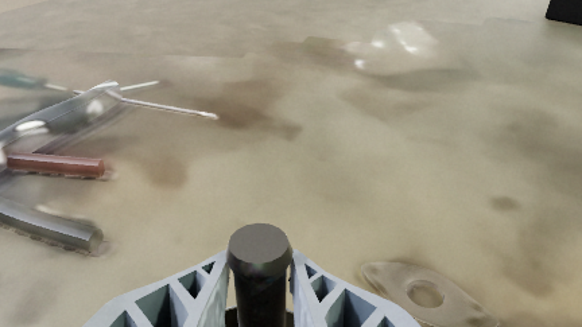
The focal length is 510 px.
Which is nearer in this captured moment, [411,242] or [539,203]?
[411,242]

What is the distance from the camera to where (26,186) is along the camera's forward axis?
39.1cm

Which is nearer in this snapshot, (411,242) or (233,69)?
(411,242)

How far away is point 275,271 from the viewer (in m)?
0.105

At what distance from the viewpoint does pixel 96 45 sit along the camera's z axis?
2.086 feet

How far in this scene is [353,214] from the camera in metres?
0.382

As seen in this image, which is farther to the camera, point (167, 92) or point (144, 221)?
point (167, 92)

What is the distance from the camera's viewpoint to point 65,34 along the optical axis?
0.663m

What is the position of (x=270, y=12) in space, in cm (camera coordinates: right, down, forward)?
(-3.2, -22.6, 76.4)

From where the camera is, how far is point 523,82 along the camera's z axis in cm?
58.8

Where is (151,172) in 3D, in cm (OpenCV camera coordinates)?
(-11.5, 0.8, 41.4)

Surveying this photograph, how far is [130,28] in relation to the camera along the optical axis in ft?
2.256

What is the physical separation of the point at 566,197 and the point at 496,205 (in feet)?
0.199

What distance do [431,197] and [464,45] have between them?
349 millimetres

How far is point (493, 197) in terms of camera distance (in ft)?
1.338

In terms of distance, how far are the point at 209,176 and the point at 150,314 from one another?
0.328 meters

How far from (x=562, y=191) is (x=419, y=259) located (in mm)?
154
